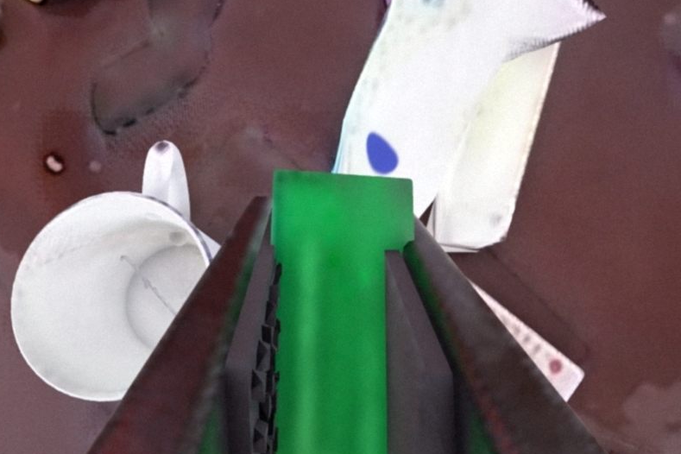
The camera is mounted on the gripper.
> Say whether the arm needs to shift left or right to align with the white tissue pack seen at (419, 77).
right
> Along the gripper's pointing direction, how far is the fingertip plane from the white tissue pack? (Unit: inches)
7.3 inches
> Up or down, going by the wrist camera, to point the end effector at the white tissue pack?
up
